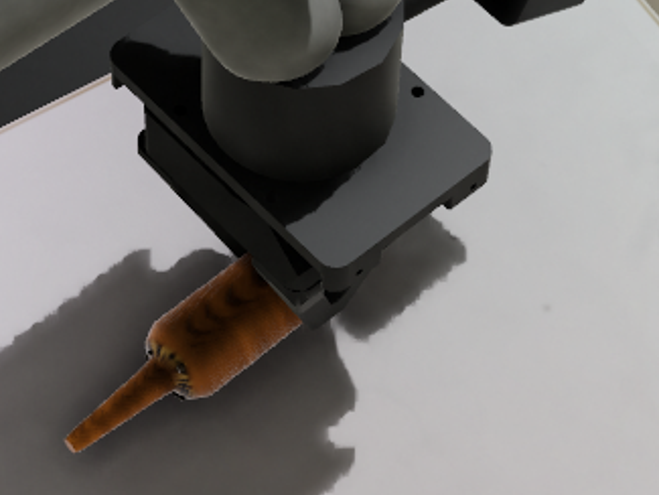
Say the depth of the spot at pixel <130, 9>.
roughly 100.5 centimeters
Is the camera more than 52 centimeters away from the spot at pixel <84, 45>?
yes
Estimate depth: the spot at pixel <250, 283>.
roughly 83.6 centimeters
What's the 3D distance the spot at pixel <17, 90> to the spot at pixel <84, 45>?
roughly 3.1 centimeters
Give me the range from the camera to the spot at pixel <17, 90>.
roughly 98.6 centimeters
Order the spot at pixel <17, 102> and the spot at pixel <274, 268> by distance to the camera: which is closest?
the spot at pixel <274, 268>
